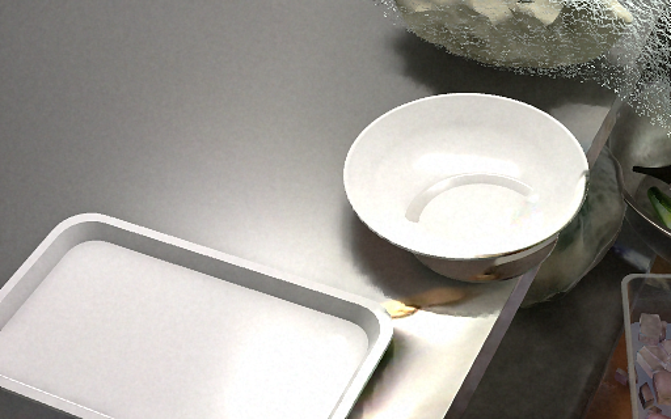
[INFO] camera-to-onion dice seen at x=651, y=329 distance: 145.5 centimeters.
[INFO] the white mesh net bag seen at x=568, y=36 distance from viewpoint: 112.2 centimeters.
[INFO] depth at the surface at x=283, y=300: 98.9 centimeters.
